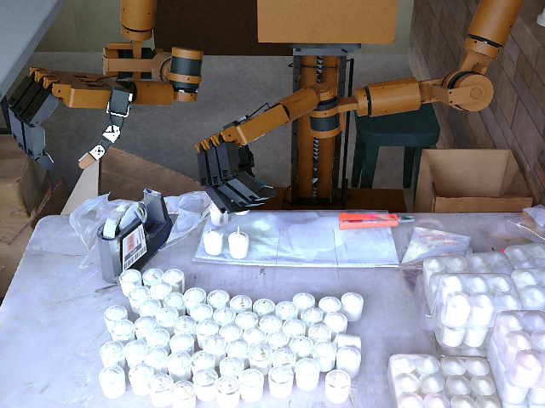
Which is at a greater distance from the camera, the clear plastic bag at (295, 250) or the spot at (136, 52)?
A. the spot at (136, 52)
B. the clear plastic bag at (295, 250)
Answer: A. the spot at (136, 52)
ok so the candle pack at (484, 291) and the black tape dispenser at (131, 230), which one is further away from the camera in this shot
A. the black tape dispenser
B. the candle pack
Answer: A. the black tape dispenser
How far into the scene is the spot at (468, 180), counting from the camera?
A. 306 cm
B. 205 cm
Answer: B. 205 cm
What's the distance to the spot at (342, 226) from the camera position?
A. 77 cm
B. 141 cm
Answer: B. 141 cm
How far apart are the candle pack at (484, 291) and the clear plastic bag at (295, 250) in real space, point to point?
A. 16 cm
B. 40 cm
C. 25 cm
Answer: B. 40 cm
